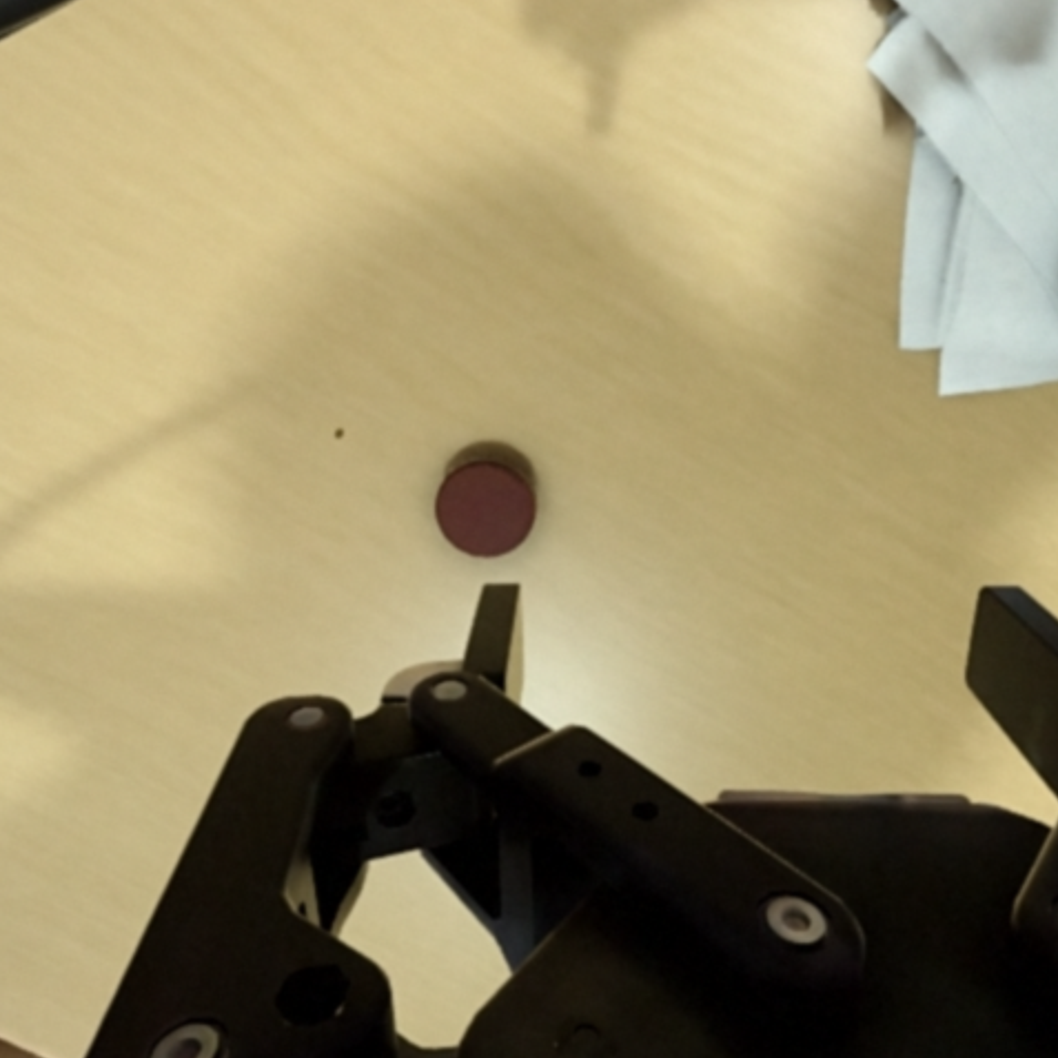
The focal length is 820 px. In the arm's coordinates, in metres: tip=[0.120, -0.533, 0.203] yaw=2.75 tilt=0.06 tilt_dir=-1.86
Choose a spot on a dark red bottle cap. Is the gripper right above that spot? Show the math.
Dark red bottle cap: at (484, 504)
Going straight down, the gripper lands at: (665, 447)
Offset right in the image: about -0.071 m
Offset up in the image: about -0.022 m
Image right, in the arm's axes = (cos(yaw), sin(yaw)) = (cos(2.75), sin(2.75)) = (-0.924, 0.382)
Image up, in the arm's axes = (-sin(yaw), cos(yaw)) = (-0.382, -0.924)
Move = offset right * image right + offset up * image up = -0.071 * (-0.924, 0.382) + (-0.022) * (-0.382, -0.924) = (0.074, -0.007) m
New position = tip + move = (0.120, -0.533) + (0.074, -0.007) = (0.194, -0.540) m
Distance to move = sqrt(0.074^2 + (-0.007)^2) = 0.074 m
Lined up (within 0.02 m)? 0.074 >= 0.02, so no
